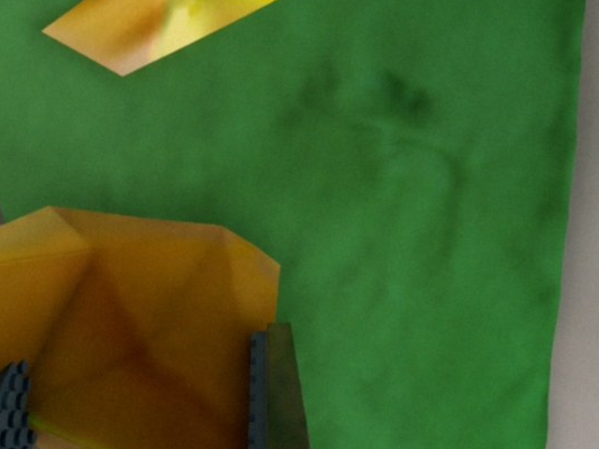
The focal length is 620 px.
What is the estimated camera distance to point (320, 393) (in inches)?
7.15

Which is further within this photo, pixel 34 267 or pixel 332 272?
pixel 332 272

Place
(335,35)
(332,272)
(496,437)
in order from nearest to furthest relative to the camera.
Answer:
(335,35)
(332,272)
(496,437)

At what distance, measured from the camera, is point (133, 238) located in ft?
0.413

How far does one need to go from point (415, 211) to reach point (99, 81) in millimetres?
87

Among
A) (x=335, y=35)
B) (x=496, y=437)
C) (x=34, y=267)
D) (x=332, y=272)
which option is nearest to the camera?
(x=34, y=267)

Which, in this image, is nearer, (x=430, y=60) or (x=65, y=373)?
(x=65, y=373)

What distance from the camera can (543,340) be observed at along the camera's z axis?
0.595ft

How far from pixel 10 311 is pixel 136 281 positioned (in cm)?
2.6

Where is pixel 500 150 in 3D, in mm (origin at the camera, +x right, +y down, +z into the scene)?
(51, -19, 160)

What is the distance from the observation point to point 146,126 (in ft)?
0.498

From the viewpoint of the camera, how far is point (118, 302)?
0.411 ft

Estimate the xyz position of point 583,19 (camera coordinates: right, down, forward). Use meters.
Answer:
(0.067, -0.048, 0.149)

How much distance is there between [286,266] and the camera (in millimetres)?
169

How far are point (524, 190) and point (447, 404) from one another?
0.221ft

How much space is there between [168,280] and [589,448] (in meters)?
0.147

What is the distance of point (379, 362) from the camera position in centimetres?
18.2

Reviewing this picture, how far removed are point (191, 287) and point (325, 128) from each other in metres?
0.052

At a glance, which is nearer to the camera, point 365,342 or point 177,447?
point 177,447

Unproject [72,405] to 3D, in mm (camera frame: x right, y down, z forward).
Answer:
(-45, 36, 121)

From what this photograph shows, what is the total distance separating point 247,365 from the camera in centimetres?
12.6

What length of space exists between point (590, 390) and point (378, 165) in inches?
3.89

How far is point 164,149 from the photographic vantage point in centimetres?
15.4
